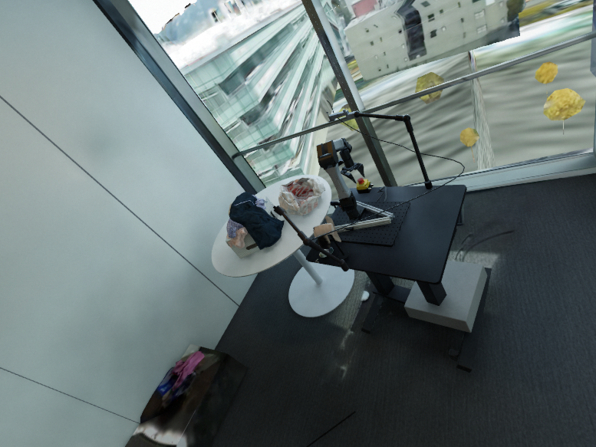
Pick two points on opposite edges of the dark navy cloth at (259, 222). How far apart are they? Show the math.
True size ≈ 40.4 cm
Edge pixels: (235, 198), (277, 240)
Size in pixels = √((277 - 235)² + (240 - 198)²) = 59 px
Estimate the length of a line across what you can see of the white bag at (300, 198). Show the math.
True size ≈ 27.7 cm
Edge pixels: (299, 215), (303, 177)
Size in pixels = √((303 - 299)² + (215 - 177)²) = 38 px
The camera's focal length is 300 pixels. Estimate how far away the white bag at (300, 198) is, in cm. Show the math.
Distance from the camera = focal length × true size / size in pixels = 300 × 27.7 / 38 = 218.7 cm
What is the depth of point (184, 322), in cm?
242.3
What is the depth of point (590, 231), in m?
1.916
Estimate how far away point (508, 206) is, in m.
2.340
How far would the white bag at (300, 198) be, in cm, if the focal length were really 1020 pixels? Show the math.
Distance from the camera = focal length × true size / size in pixels = 1020 × 27.7 / 38 = 743.5 cm
